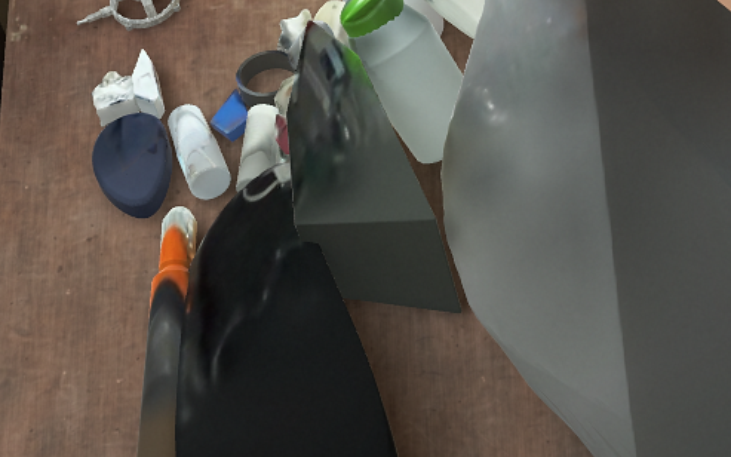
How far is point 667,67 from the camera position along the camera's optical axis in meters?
2.993

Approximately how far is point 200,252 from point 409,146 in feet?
0.884

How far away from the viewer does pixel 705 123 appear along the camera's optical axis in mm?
2959

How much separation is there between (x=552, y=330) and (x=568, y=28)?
13.30 inches

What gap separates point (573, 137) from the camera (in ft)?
9.902

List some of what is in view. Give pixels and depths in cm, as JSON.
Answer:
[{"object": "big translucent bag", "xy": [681, 217], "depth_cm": 290.0}]

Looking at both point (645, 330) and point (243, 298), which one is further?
point (243, 298)

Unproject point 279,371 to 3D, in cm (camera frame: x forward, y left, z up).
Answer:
(306.7, 9.2, -15.3)

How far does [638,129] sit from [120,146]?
2.349ft

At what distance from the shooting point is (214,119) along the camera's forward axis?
341.2cm

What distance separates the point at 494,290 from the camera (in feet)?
9.874

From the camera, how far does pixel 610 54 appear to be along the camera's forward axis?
118.69 inches

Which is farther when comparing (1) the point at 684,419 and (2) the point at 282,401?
(2) the point at 282,401

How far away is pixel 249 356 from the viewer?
3.097m

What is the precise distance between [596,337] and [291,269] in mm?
399

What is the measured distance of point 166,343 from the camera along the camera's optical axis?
10.376 feet

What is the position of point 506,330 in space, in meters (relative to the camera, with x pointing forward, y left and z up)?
(2.983, -0.146, -0.106)
